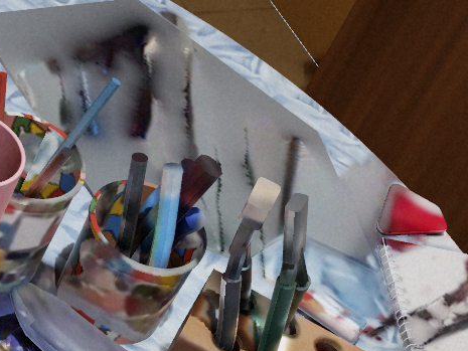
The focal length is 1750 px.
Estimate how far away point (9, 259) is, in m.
1.305
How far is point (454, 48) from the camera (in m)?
2.125
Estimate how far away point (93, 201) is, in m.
1.309
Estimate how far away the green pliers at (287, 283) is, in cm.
123.5
